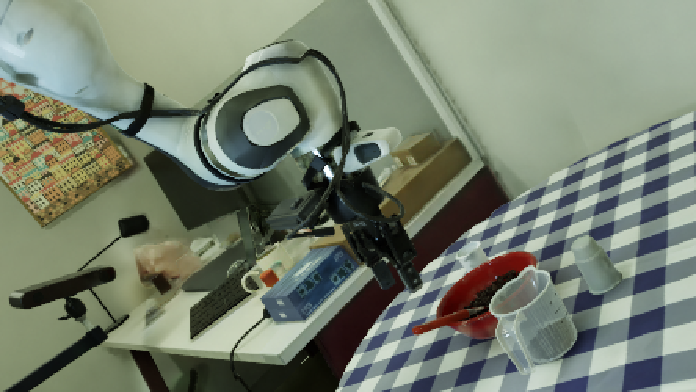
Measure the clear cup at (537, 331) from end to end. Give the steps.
Real size ≈ 11.1 cm
Edge pixels: (508, 282), (554, 360)
Size in pixels = √((554 − 508)² + (360 − 282)²) = 91 px
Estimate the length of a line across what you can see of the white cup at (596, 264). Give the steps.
Real size ≈ 7.6 cm
Edge pixels: (584, 236), (609, 291)
Size in pixels = √((609 − 584)² + (291 − 236)²) = 60 px
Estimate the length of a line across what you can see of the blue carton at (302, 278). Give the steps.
Real size ≈ 21.1 cm
Edge pixels: (271, 310), (335, 246)
Size in pixels = √((335 − 271)² + (310 − 246)²) = 91 px
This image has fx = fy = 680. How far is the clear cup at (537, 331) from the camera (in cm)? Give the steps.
Depth = focal length × real size ÷ size in pixels = 680 × 11.1 ÷ 91 = 82.9 cm
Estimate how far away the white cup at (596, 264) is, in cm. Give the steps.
Depth = focal length × real size ÷ size in pixels = 680 × 7.6 ÷ 60 = 86.1 cm
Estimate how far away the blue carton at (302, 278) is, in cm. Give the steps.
Depth = focal length × real size ÷ size in pixels = 680 × 21.1 ÷ 91 = 157.7 cm
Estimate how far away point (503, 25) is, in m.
1.516
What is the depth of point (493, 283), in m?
1.003
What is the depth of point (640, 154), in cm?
117.4
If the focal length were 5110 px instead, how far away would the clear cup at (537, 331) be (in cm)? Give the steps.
Depth = focal length × real size ÷ size in pixels = 5110 × 11.1 ÷ 91 = 623.3 cm
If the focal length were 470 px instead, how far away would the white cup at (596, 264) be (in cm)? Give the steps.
Depth = focal length × real size ÷ size in pixels = 470 × 7.6 ÷ 60 = 59.5 cm
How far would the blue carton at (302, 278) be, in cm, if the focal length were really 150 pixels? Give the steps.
Depth = focal length × real size ÷ size in pixels = 150 × 21.1 ÷ 91 = 34.8 cm
